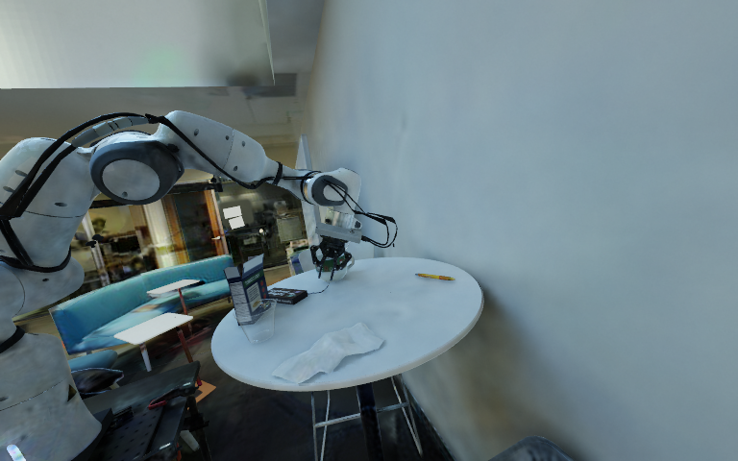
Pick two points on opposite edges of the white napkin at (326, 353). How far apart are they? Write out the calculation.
Actual span ≈ 18.6 cm
Opposite edges: (282, 377), (371, 330)
Apparent span = sqrt((371 - 282)^2 + (377 - 330)^2) = 101 px
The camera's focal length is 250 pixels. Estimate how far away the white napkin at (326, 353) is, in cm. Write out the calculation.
Depth = focal length * actual span / apparent span = 250 * 18.6 / 101 = 46.0 cm
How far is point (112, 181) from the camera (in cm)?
38.6
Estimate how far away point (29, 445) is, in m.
0.42
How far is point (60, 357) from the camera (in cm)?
47.9
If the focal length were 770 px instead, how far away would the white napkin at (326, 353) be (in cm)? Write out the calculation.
Depth = focal length * actual span / apparent span = 770 * 18.6 / 101 = 141.8 cm
